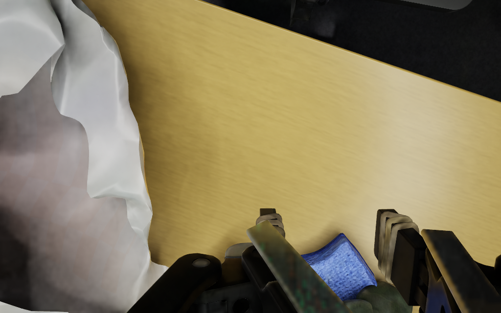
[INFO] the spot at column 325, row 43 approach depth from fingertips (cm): 22.5
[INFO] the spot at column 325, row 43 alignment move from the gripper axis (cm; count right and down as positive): [4.1, -8.7]
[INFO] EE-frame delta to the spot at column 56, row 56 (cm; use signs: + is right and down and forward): [-17.7, -7.4, 14.7]
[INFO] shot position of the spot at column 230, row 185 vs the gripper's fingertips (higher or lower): higher
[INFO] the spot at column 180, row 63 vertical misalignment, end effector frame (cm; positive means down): -6.8
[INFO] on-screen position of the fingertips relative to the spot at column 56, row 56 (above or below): below
